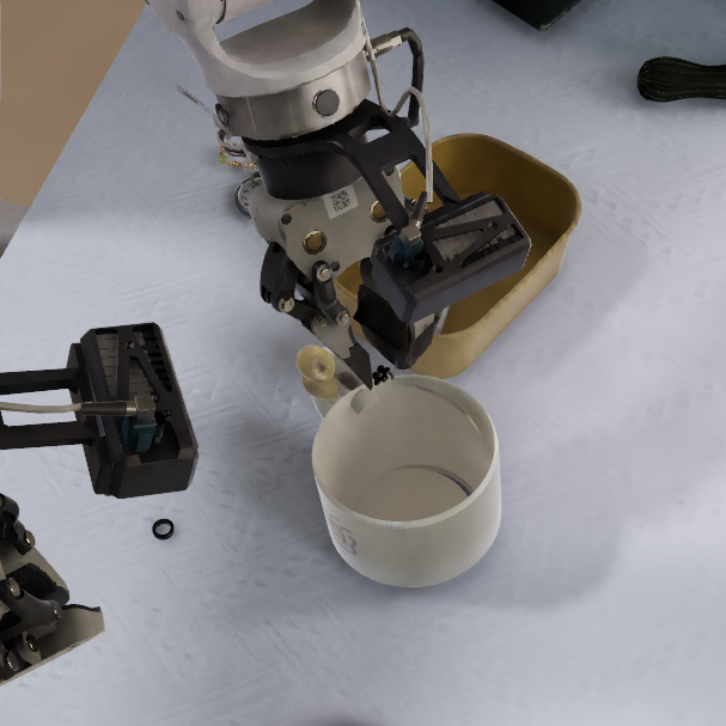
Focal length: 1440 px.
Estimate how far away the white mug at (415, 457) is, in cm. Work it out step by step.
True size ≈ 10.6 cm
Edge pixels: (314, 474), (498, 445)
Size in the image = √((498 − 314)² + (474 − 445)²) = 186 px
Depth = focal length × true size / size in the image = 1440 × 10.6 / 186 = 82.1 cm
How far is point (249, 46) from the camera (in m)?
0.700
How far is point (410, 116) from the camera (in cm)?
75.5
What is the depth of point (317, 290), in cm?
72.6
